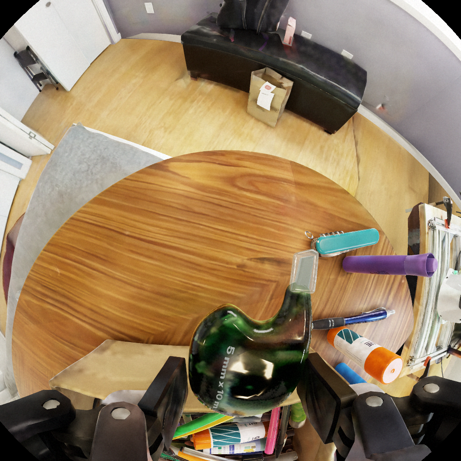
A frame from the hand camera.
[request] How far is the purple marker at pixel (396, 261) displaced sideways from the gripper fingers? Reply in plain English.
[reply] The lateral offset of the purple marker at pixel (396, 261) from the gripper fingertips is 12.8 cm right.
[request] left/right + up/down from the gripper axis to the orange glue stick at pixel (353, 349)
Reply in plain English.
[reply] In the gripper's own frame, pointing the fingers straight at the orange glue stick at pixel (353, 349) calls for a shift of 11.0 cm right and 3.9 cm down.
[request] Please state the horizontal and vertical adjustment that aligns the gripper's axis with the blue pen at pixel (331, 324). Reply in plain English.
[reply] The sideways and vertical offset from the gripper's axis to the blue pen at pixel (331, 324) is 10.5 cm right and 2.5 cm down.
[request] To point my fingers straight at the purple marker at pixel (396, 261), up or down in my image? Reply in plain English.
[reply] For pointing at the purple marker at pixel (396, 261), the required shift in the wrist image is up.
